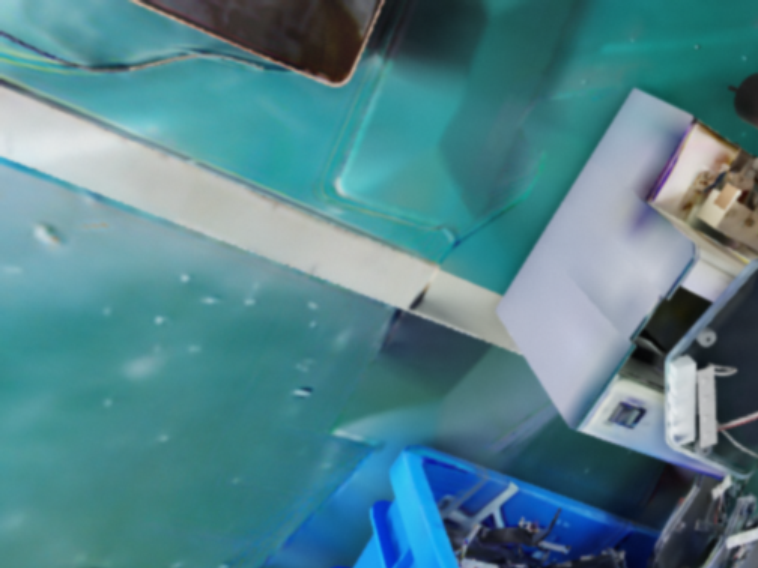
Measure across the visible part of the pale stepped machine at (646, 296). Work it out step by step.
True size ≈ 19.3 cm
Endpoints: (595, 435), (709, 126)
Apparent size = √((709 − 595)² + (435 − 126)²) = 329 px
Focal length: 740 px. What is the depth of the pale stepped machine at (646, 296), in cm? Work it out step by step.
Depth = focal length × true size ÷ apparent size = 740 × 19.3 ÷ 329 = 43.4 cm
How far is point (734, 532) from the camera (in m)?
0.664
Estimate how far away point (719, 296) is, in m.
0.401
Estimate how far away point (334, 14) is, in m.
0.391
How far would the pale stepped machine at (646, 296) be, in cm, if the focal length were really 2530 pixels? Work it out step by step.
Depth = focal length × true size ÷ apparent size = 2530 × 19.3 ÷ 329 = 148.4 cm
